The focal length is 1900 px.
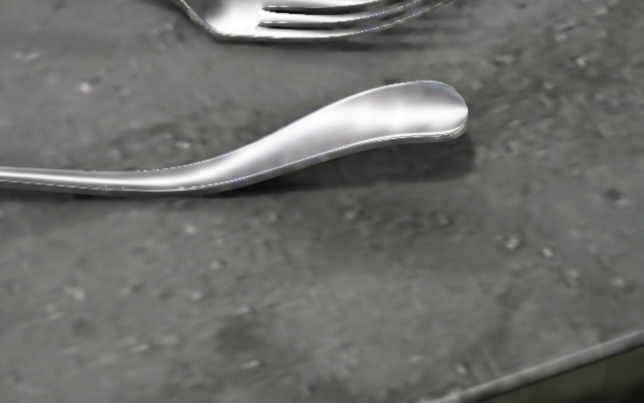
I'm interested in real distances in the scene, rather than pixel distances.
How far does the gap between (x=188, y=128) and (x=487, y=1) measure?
0.288 feet

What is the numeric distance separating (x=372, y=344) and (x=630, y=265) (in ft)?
0.208

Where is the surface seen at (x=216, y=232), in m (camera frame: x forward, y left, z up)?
(0.442, 0.024, -0.007)

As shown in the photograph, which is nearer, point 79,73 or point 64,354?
point 64,354

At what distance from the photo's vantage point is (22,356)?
0.419m

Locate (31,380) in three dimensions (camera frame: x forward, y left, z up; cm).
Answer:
(41.5, 6.3, -3.9)

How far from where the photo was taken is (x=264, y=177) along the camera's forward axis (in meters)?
0.443

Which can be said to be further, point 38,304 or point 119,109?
point 119,109

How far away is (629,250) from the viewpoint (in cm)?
43.8

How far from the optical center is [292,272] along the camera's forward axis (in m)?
0.434

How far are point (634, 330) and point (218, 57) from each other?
0.129 meters

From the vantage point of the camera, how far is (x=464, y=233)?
0.442 metres

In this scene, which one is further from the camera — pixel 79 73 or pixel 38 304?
pixel 79 73

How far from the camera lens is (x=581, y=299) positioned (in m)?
0.429

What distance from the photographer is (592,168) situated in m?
0.454

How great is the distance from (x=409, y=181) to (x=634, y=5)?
0.085 meters

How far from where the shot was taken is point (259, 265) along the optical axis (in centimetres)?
43.5

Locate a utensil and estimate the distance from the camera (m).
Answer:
[224,20], 0.485 m
